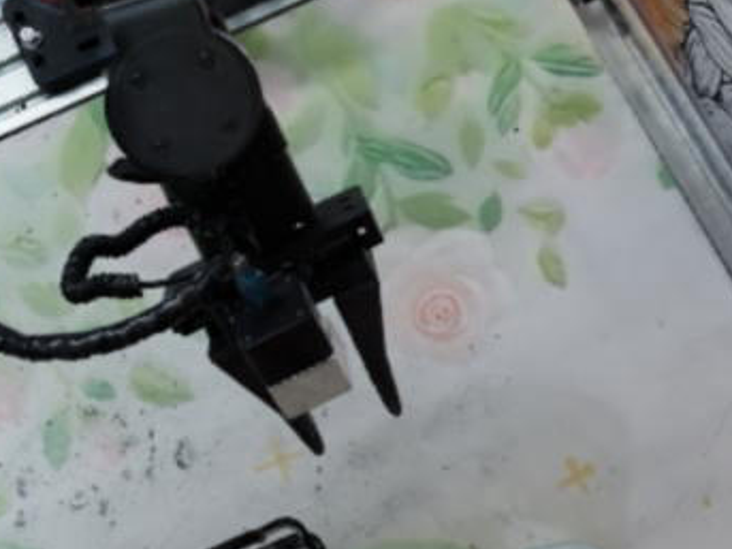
the surface at 133,511 depth from viewpoint: 872mm
depth reading for the surface at 626,530: 870mm
the surface at 491,30 camera range: 951mm
Euclidean the surface at 131,133–the surface at 129,368: 386mm
